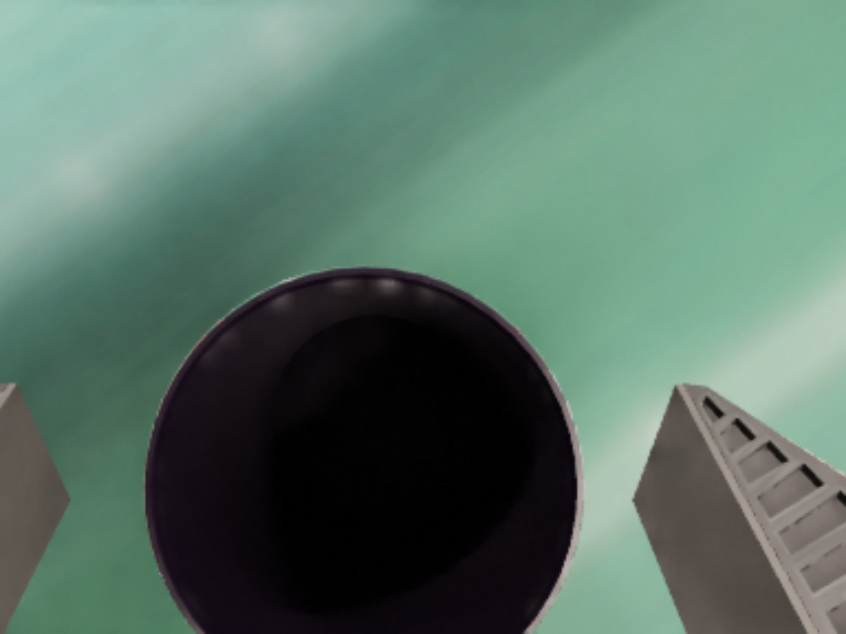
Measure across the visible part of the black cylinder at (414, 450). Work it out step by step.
Actual size ≈ 6.0 cm
Endpoints: (148, 450), (581, 450)
Apparent size = 581 - 148 = 433 px
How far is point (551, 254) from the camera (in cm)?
18.9
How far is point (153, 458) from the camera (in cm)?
8.8
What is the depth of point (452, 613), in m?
0.11
